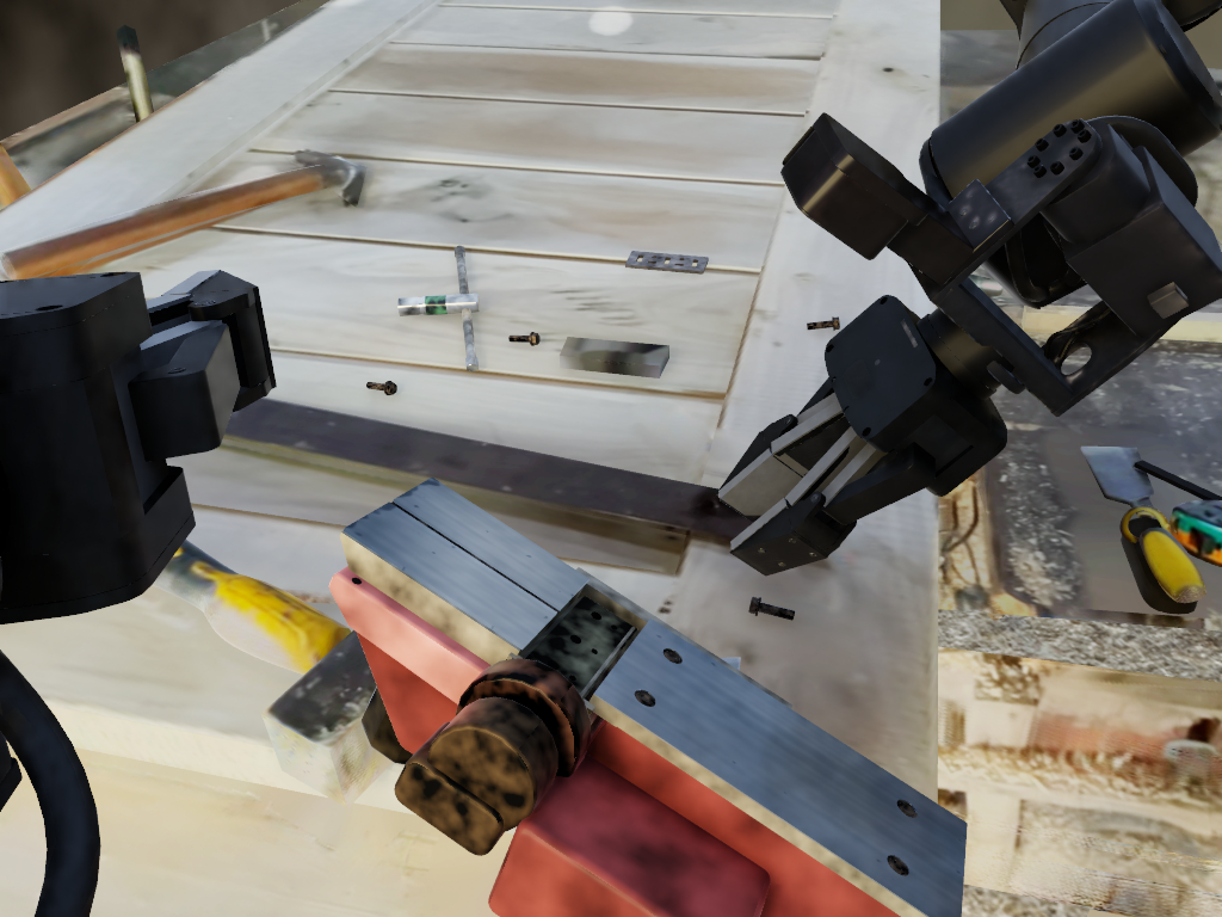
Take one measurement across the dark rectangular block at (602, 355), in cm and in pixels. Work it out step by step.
Real span ≈ 7.9 cm
Edge pixels: (561, 351), (667, 362)
Apparent span = √((667 - 561)² + (362 - 351)²) = 107 px
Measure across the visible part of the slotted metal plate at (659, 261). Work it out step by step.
Real span ≈ 6.8 cm
Edge pixels: (627, 259), (706, 265)
Apparent span = √((706 - 627)² + (265 - 259)²) = 79 px
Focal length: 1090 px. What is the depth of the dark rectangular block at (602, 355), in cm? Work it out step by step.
Depth = focal length × real span / apparent span = 1090 × 7.9 / 107 = 80.5 cm
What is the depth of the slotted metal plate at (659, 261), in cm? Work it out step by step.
Depth = focal length × real span / apparent span = 1090 × 6.8 / 79 = 93.8 cm
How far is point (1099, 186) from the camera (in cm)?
42.8
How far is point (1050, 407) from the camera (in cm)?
49.6
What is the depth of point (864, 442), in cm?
50.6
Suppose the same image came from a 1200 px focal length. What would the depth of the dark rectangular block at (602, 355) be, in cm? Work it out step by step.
Depth = focal length × real span / apparent span = 1200 × 7.9 / 107 = 88.6 cm
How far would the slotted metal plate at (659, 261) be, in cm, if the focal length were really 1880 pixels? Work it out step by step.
Depth = focal length × real span / apparent span = 1880 × 6.8 / 79 = 161.8 cm
